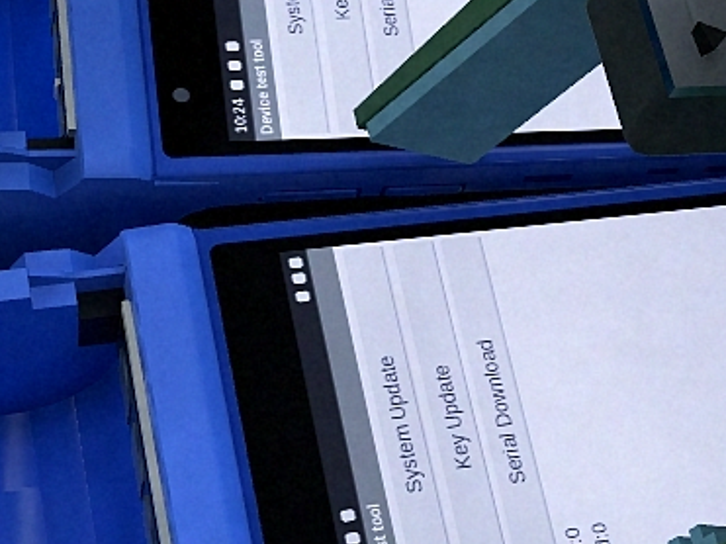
How far away from the viewer does the spot at pixel (406, 69) sit, in cm? Tell me briefly.
Answer:
Roughly 34.5 cm from the viewpoint.
depth from camera for the spot at pixel (98, 357)
Report lengths in cm. Answer in a sentence.
Answer:
The depth is 38.5 cm.
What's the range from the camera to the spot at pixel (546, 433), in cm? Tell me briefly.
Answer:
36.5 cm from the camera.
